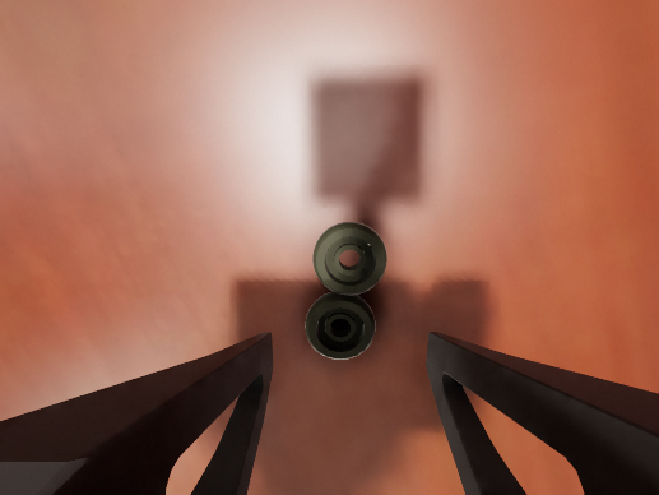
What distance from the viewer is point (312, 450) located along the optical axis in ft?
0.467

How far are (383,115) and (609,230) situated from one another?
0.098 meters

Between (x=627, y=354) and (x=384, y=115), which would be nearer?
(x=384, y=115)

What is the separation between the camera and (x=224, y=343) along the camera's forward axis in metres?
0.129

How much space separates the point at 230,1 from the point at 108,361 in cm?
14.9

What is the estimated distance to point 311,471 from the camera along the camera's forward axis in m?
0.145

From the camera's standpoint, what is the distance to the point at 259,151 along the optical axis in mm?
109

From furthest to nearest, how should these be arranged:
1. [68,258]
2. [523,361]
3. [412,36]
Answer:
1. [68,258]
2. [412,36]
3. [523,361]

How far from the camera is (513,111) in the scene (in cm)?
10.4

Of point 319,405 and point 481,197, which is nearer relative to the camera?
point 481,197

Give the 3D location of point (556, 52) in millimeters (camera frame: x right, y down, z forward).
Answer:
(77, -66, 99)

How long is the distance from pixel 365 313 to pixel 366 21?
102mm

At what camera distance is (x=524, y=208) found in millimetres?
112

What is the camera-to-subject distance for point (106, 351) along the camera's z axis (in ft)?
0.431

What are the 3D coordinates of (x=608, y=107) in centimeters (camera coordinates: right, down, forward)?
(9.8, -4.9, 10.3)

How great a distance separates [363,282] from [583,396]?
0.240ft

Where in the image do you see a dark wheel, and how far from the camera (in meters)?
[318, 318], 0.116 meters

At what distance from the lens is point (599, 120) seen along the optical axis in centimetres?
10.4
